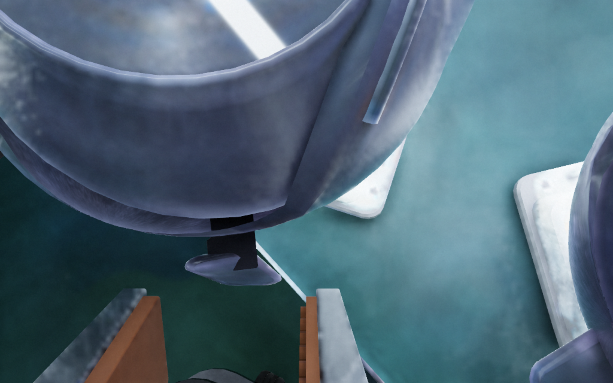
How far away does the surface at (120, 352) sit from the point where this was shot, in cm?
The surface at (120, 352) sits about 7.0 cm away.
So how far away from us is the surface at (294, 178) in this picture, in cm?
Roughly 8.0 cm from the viewpoint.
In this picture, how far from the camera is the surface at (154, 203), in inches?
Around 3.2 in.
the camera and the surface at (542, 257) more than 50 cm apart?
No
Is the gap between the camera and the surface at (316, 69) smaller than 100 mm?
Yes
